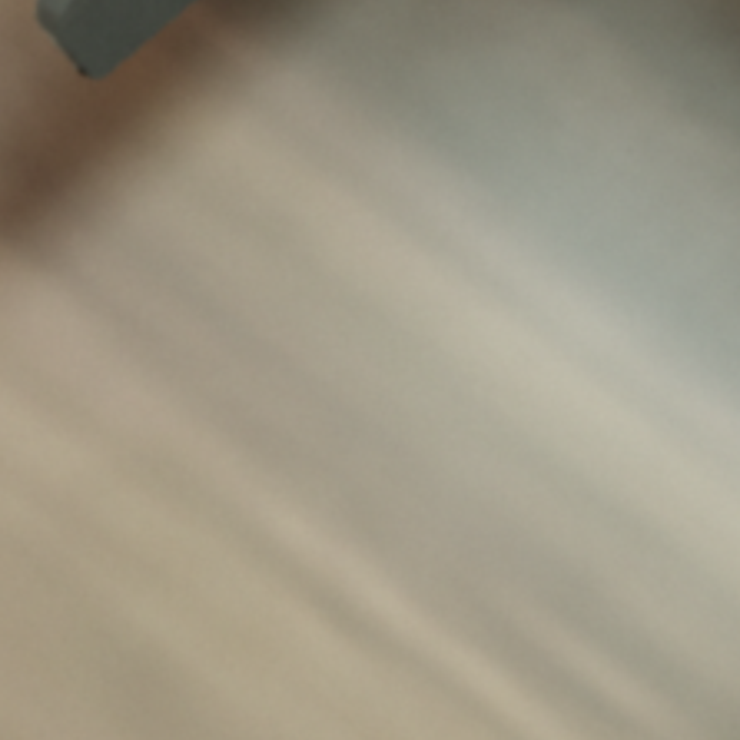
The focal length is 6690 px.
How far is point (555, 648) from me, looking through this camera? roughly 64.2cm
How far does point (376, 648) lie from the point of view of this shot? roughly 64.2cm
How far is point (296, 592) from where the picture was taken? roughly 64.5cm
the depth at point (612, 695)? roughly 63.9cm
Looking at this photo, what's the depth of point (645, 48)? roughly 68.2cm
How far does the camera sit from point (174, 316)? roughly 66.3cm
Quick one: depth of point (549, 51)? roughly 68.2cm
